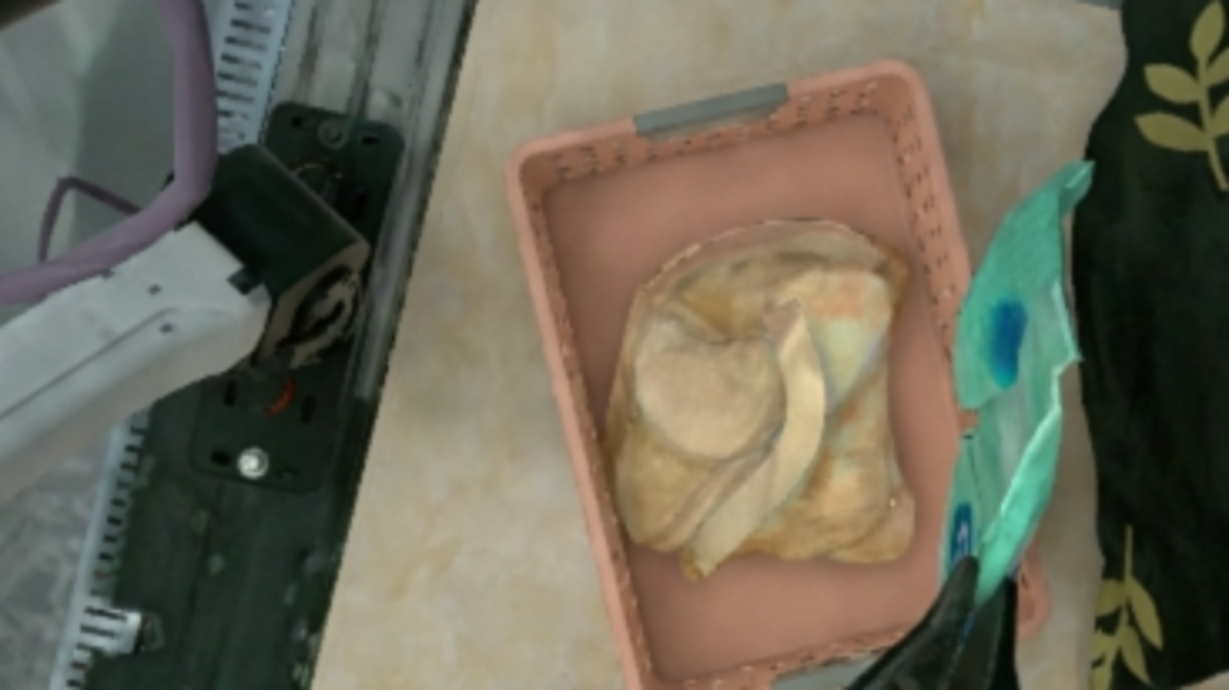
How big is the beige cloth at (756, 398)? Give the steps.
Actual size ≈ 17.1 cm
Endpoints: (754, 224), (759, 552)
Apparent size = √((759 − 754)² + (552 − 224)²) = 328 px
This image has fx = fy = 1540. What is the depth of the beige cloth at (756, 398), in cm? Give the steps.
Distance = focal length × actual size / apparent size = 1540 × 17.1 / 328 = 80.3 cm
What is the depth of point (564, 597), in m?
0.82
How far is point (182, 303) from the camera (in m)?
0.64
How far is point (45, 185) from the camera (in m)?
0.85
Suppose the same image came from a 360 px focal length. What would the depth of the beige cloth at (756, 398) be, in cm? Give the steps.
Distance = focal length × actual size / apparent size = 360 × 17.1 / 328 = 18.8 cm
